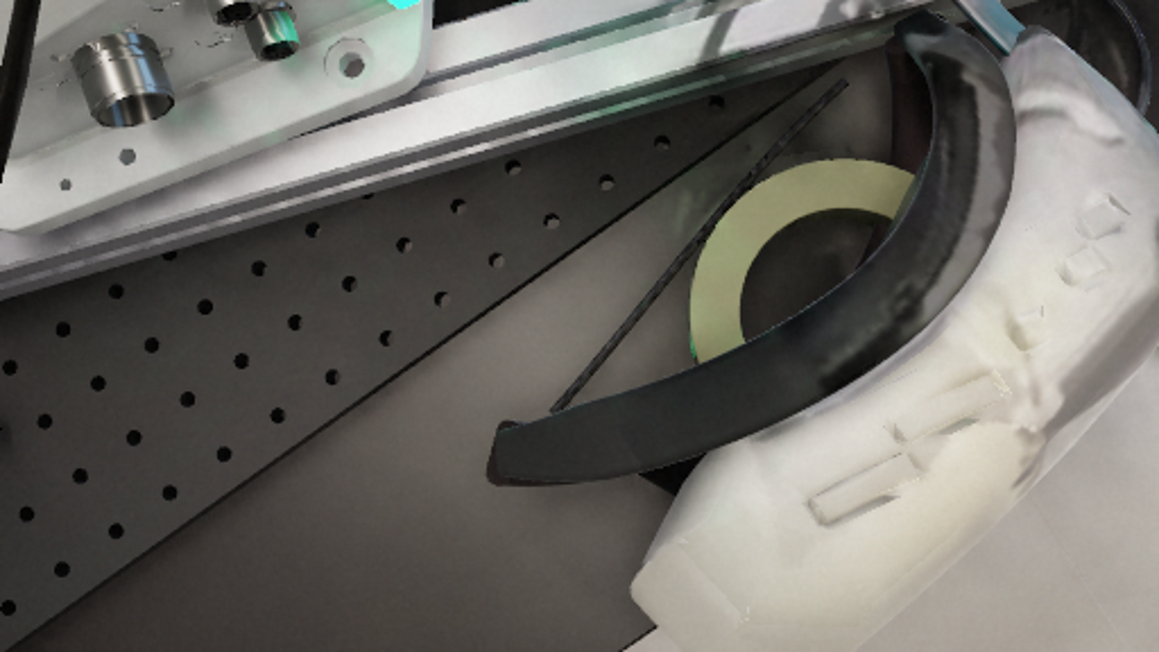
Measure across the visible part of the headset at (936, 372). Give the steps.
Real size ~ 13.6 cm
Edge pixels: (751, 188), (1042, 477)
Size in the image = sqrt((1042 - 751)**2 + (477 - 188)**2) = 410 px
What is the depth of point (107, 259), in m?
0.366
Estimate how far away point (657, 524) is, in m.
0.376
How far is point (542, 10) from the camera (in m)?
0.336
